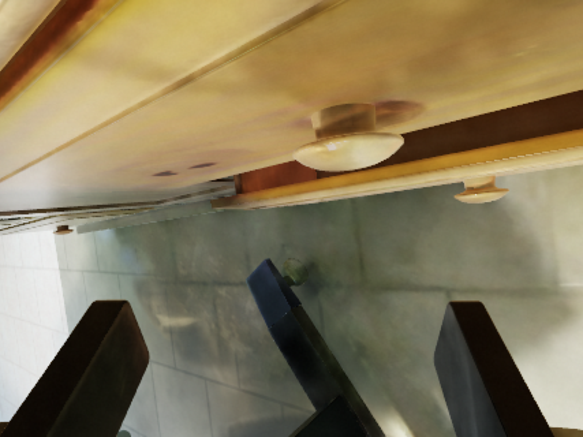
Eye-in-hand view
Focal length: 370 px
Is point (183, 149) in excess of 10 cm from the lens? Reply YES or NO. YES
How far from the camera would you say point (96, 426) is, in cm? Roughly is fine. 7 cm
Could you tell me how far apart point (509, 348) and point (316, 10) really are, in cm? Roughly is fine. 62 cm
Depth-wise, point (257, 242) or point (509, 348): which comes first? point (509, 348)
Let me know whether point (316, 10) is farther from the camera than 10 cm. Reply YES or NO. NO
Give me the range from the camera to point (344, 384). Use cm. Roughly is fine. 61 cm
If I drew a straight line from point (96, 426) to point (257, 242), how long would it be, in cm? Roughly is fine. 81 cm
